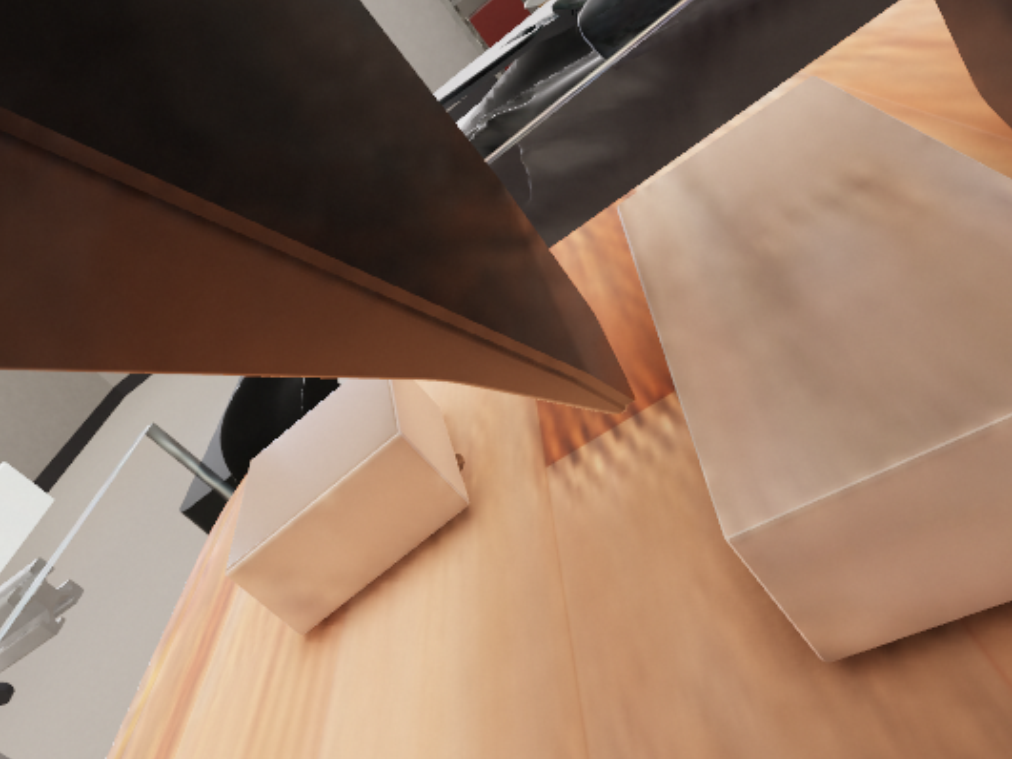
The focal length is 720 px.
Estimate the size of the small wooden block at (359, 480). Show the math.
Physical size ≈ 3.7 cm
Opposite edges: (234, 581), (442, 415)
Apparent size = √((442 - 234)² + (581 - 415)²) = 266 px
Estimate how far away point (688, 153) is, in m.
0.13
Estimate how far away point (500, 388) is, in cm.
6.0
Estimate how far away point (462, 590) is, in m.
0.08
